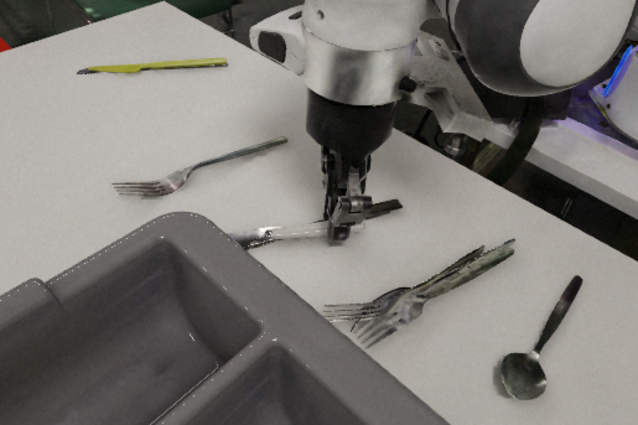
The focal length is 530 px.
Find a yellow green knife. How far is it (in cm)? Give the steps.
Pixel: (197, 62)
Opposite edges: (98, 70), (226, 61)
Size in the image = sqrt((226 - 98)**2 + (70 - 61)**2) = 128 px
Physical size ~ 17.1 cm
Depth = focal length * physical size / size in the image = 530 * 17.1 / 128 = 70.8 cm
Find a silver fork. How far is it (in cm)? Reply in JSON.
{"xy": [172, 184], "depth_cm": 57.1}
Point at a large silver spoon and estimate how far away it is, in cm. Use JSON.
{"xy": [514, 373], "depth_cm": 44.5}
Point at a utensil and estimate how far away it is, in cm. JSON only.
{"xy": [306, 229], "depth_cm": 52.7}
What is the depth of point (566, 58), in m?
0.28
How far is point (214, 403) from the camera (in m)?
0.32
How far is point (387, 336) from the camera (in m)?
0.45
